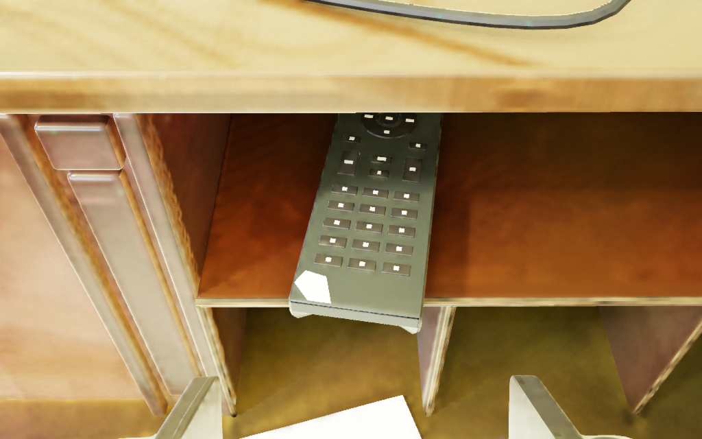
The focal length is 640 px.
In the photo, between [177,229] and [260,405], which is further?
[260,405]

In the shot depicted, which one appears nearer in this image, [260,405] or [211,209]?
[211,209]

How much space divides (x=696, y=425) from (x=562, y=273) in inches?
6.14

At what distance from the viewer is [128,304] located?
0.918ft

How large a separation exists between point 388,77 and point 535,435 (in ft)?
0.342

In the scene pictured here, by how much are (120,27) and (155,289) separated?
115mm

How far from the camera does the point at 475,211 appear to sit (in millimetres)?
305

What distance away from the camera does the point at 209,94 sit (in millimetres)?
191

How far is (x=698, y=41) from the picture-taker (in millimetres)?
195

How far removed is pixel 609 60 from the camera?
189 mm

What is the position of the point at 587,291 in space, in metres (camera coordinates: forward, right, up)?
(0.275, 0.101, -0.031)

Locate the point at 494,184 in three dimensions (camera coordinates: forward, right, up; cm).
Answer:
(31.7, 7.1, 1.7)

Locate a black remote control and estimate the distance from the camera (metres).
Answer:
(358, 191), 0.279 metres

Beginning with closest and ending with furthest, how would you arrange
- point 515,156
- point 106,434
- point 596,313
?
point 515,156, point 106,434, point 596,313

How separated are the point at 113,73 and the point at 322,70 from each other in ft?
0.199

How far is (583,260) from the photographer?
0.286 meters

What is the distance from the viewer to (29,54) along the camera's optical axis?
0.626ft

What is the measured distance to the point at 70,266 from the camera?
271 mm

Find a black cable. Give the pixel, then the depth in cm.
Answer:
(601, 10), 18.0 cm
